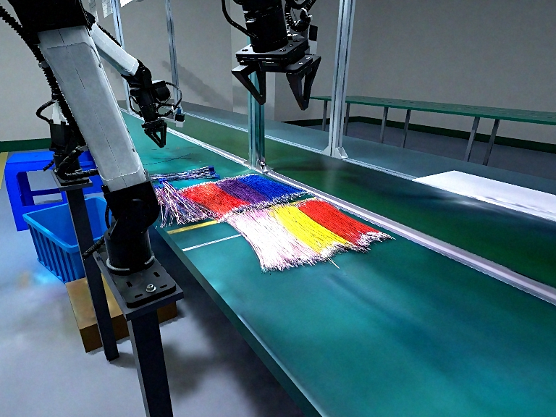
Question: How big is the depth gap between the spot at pixel x=93, y=200 and the spot at pixel x=305, y=154? I need it in cm. Answer in JSON.
Answer: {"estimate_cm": 62.0}

Question: How big is the depth gap between the spot at pixel x=333, y=242 and the spot at pixel x=271, y=38? I need it in cm. Answer in JSON.
Answer: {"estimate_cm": 16.3}

Question: How big is the depth gap between the spot at pixel x=153, y=392 and the spot at pixel x=479, y=345? I need it in cm. Answer in JSON.
Answer: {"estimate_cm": 19.6}

Question: Camera-to-spot at pixel x=111, y=339 range? I need it in cm. Answer in JSON.
Answer: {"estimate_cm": 118.9}

Question: Estimate the real-world distance between the spot at pixel x=479, y=345 and the spot at pixel x=333, y=242. I need it in cm. Answer in JSON.
Answer: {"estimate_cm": 28.6}

